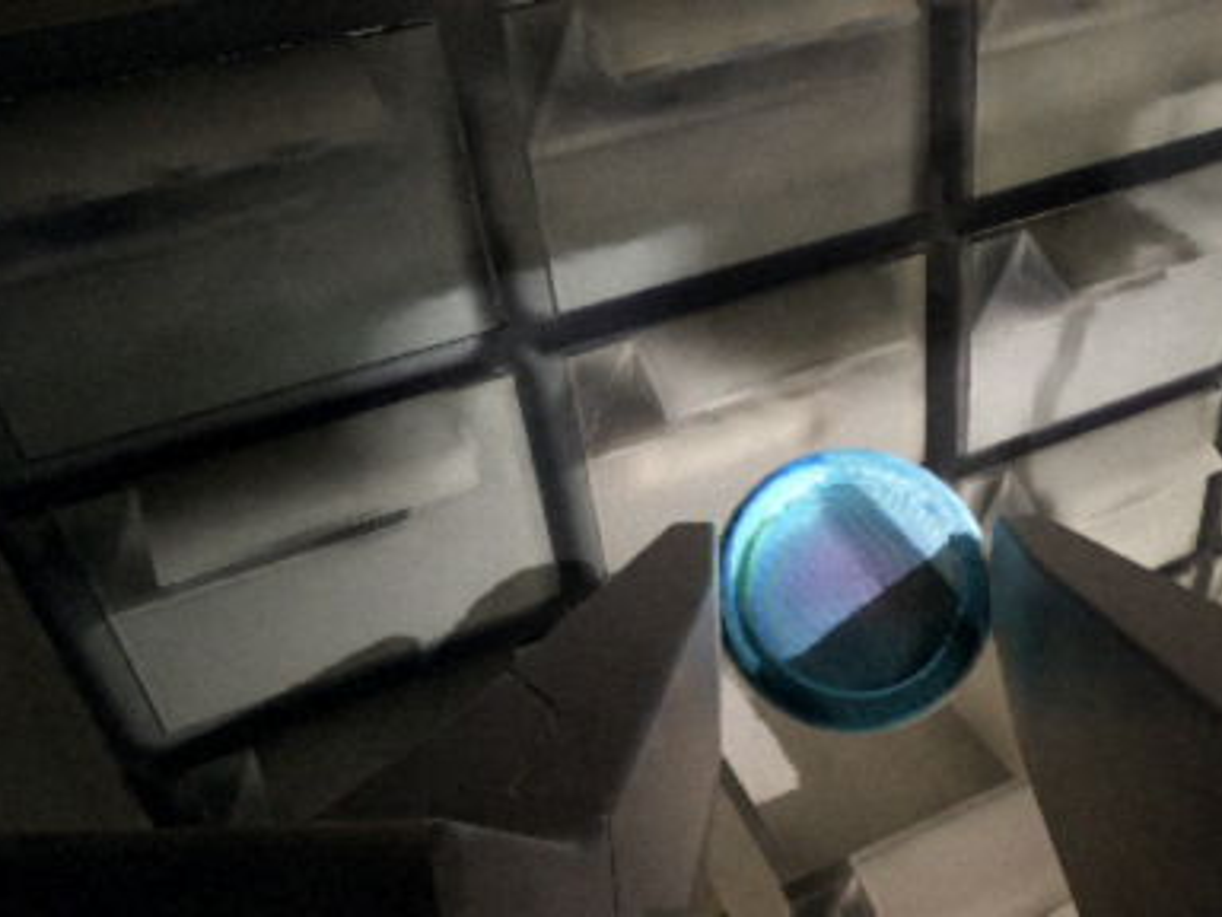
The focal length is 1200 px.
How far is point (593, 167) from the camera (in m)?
0.120
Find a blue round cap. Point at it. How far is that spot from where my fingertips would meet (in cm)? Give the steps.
Where the fingertips would meet: pixel (832, 573), depth ≈ 11.1 cm
Blue round cap: pixel (813, 539), depth ≈ 10.8 cm
Ahead = object depth - fingertip depth = 10.8 - 11.1 = -0.3 cm
Right of the fingertips ≈ -0.2 cm
Down from the fingertips ≈ -0.3 cm
Distance = √(ahead² + right² + down²) = √((-0.3)² + (-0.2)² + (-0.3)²) = 0.5 cm
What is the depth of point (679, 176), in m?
0.125
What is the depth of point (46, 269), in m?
0.104
